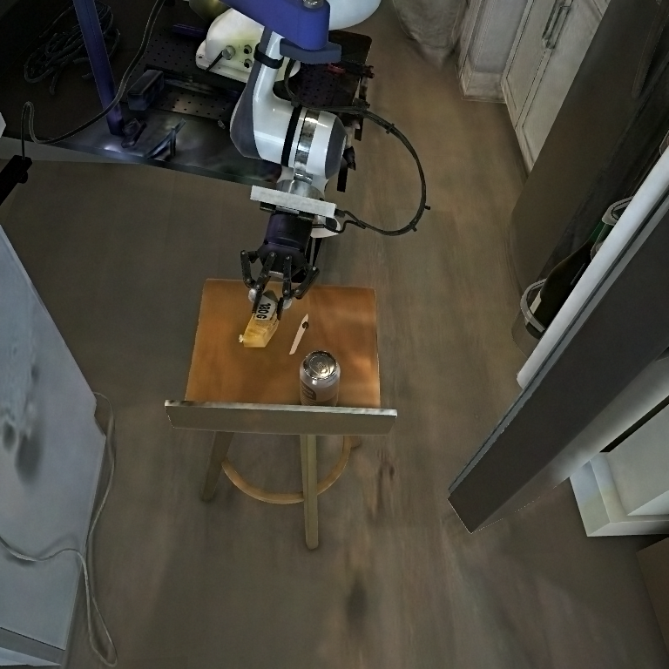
the surface at <288, 528> camera distance	1.458 m.
front-most of the yellow cheese package at <259, 324>, the surface at <213, 153>	The yellow cheese package at <259, 324>.
range the grey can at <315, 375> to the yellow cheese package at <259, 324>	0.124 m.
the surface at <71, 47> z-depth	1.261 m.
viewer distance to the surface at <37, 606>	1.110 m.
distance to the surface at <208, 434> minus distance to the surface at <348, 380>	0.550 m.
